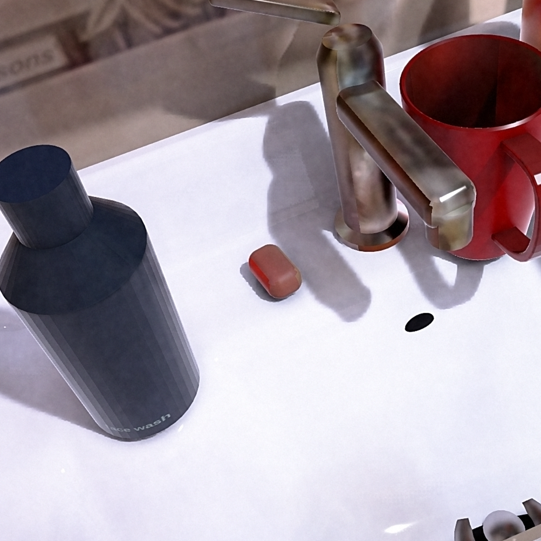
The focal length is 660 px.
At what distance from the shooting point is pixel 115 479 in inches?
13.53

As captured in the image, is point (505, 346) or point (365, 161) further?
point (505, 346)

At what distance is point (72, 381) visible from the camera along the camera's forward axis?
0.296 metres

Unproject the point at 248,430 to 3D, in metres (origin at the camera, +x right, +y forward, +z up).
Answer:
(-0.012, 0.376, -0.090)

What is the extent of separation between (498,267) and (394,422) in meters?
0.111

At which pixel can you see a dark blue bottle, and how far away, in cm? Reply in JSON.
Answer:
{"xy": [129, 344], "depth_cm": 27.7}

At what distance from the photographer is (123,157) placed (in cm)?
40.2

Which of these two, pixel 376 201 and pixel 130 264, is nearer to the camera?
pixel 130 264

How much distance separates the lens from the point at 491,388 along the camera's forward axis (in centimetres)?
40.6

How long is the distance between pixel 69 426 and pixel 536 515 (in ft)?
0.909

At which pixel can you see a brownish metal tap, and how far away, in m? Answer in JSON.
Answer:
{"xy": [382, 148], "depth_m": 0.299}

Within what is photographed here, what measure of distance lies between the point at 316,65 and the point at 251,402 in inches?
8.15

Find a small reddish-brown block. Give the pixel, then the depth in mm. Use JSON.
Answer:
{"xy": [274, 267], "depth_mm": 381}

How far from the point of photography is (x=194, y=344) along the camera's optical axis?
378 mm

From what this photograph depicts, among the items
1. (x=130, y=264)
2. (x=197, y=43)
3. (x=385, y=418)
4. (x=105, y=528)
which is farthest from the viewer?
(x=385, y=418)

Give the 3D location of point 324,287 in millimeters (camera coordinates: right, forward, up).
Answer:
(32, 388, -10)

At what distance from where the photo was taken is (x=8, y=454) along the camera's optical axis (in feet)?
1.144

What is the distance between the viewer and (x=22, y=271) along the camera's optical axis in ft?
0.807

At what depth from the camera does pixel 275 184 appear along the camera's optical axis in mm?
422

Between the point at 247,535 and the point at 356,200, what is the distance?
0.198 m
